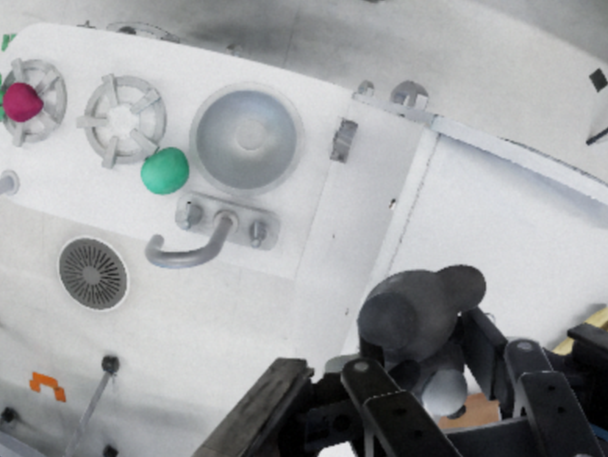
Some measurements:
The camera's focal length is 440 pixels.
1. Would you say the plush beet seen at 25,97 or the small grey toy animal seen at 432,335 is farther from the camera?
The plush beet, it's more distant.
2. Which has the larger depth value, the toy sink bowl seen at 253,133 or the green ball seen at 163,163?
The more distant is the toy sink bowl.
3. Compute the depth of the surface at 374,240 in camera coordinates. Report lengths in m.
Looks like 0.270m.
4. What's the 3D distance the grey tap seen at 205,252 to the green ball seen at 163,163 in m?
I'd say 0.148m.
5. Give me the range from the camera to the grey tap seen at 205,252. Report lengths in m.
It's about 0.505m away.
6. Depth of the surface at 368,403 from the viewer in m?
0.094m from the camera.
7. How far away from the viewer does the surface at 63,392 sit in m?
About 1.317m.
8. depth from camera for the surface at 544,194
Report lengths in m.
About 0.240m from the camera.
